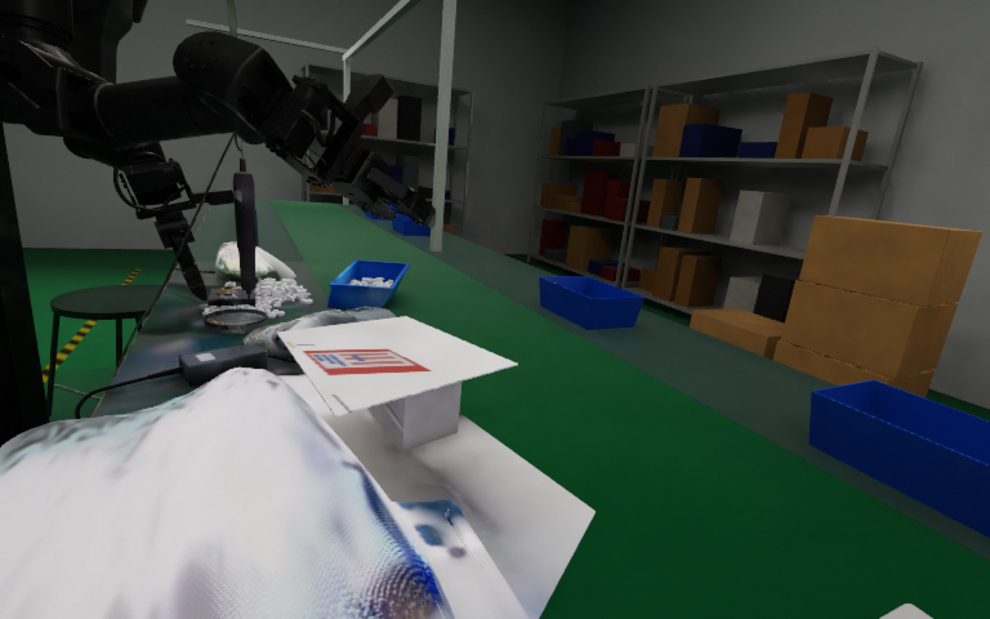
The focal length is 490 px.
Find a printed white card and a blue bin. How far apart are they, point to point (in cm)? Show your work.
Printed white card: pixel (338, 360), depth: about 60.8 cm
Blue bin: pixel (339, 297), depth: about 114.9 cm
Gap across the image: about 19.1 cm
Depth gap = 114.9 - 60.8 = 54.1 cm
Straight-line distance = sqrt(gap across the image^2 + depth gap^2) = sqrt(19.1^2 + 54.1^2) = 57.4 cm
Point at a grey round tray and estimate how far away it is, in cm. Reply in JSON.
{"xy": [239, 320], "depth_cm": 97.5}
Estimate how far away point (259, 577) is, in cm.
31.8
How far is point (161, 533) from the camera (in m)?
0.36
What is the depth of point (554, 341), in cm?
107.2
